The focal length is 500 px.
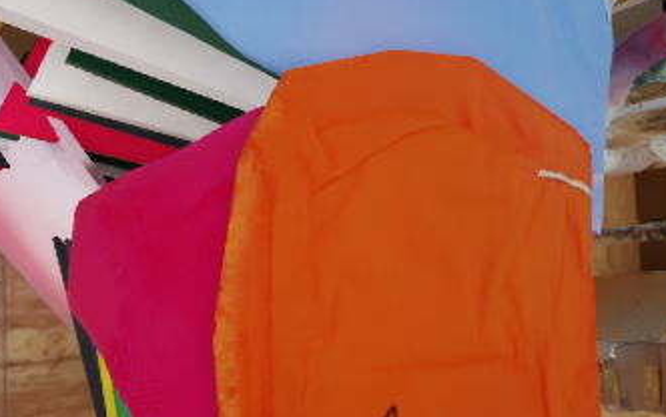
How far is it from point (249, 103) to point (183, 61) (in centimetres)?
4.0

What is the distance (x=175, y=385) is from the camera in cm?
17.3

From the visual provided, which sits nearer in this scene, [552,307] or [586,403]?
[552,307]

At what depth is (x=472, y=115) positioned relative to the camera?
239 millimetres

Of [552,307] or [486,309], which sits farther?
[552,307]

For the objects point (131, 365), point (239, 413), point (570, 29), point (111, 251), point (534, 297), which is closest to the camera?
point (239, 413)

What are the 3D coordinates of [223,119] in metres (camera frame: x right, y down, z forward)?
(-0.063, -0.050, 0.292)

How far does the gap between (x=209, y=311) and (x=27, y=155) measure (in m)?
0.26

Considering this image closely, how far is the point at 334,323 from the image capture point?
0.569 feet

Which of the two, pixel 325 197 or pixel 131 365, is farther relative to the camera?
pixel 131 365

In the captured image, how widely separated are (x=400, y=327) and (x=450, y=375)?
42 mm

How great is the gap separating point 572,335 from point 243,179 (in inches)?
9.75

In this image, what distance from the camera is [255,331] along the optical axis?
15.2 centimetres

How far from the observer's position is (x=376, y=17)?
209 mm

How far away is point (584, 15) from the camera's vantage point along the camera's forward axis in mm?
380

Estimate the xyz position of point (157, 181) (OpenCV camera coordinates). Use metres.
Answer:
(-0.076, -0.011, 0.218)

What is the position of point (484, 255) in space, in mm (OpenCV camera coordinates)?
(73, 24, 239)

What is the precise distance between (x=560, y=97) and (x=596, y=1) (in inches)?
4.96

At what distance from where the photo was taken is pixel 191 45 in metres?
0.24

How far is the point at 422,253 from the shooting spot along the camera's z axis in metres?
0.21

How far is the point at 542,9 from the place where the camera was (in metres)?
0.33

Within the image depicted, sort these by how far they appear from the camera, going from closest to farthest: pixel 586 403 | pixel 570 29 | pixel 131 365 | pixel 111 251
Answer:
pixel 131 365, pixel 111 251, pixel 586 403, pixel 570 29

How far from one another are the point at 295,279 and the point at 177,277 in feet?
0.18
